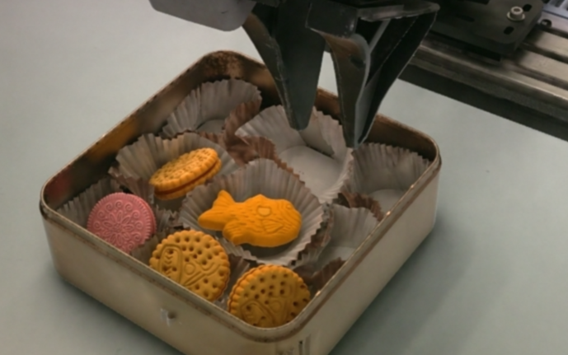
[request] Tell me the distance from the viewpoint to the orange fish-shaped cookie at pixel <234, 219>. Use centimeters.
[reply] 63.6 centimetres
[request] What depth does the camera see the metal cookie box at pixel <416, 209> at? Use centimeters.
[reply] 61.6 centimetres
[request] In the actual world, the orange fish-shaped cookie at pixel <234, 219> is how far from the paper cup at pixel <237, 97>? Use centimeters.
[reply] 12.0 centimetres
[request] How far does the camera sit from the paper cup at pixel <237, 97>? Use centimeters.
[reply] 72.4 centimetres
